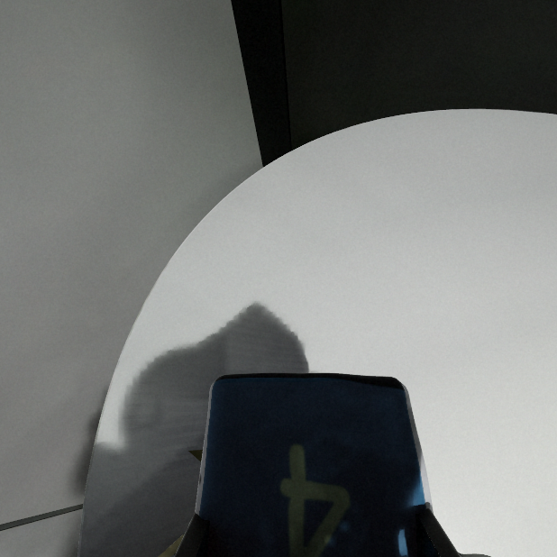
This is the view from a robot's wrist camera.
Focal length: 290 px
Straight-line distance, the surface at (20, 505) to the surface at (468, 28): 125 cm.
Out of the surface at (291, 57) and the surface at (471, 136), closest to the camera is the surface at (471, 136).
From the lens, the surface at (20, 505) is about 55 cm away.
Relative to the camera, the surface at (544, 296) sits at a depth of 33 cm.
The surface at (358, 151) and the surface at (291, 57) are 50 cm apart.
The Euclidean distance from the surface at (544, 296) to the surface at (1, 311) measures 70 cm.
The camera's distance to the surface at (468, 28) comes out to 56 cm.
